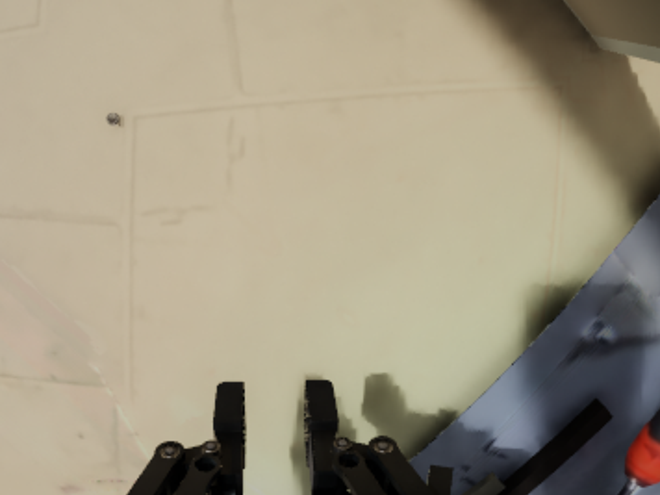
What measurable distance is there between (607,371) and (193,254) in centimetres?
17.4

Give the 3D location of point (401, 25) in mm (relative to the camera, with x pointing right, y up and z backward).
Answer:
(28, 82, -214)

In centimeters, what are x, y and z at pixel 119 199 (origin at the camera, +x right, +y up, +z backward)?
(-7.6, 1.7, -21.1)

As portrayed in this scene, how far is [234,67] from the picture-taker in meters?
0.209

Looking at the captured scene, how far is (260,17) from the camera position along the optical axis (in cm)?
20.7

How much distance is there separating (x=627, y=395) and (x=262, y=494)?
0.160 metres

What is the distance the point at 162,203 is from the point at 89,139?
36 mm

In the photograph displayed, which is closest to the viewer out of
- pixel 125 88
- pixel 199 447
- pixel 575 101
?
pixel 199 447

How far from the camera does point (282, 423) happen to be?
232 millimetres

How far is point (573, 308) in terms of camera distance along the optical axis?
227mm

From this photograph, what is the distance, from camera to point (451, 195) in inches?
8.90

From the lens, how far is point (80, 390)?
0.220 metres

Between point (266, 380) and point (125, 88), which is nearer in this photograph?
point (125, 88)

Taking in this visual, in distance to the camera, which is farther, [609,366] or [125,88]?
[609,366]

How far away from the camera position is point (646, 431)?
23.0cm

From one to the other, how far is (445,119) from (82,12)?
14.1 centimetres

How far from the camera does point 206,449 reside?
144 millimetres

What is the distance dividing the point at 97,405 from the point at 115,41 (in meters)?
0.140

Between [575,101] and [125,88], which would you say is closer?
[125,88]

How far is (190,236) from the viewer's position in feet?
0.709

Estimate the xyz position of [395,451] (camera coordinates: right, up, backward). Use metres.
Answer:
(0.017, -0.051, -0.146)

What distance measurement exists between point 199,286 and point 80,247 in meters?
0.047

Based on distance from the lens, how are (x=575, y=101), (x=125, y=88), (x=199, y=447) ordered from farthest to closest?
(x=575, y=101) > (x=125, y=88) > (x=199, y=447)
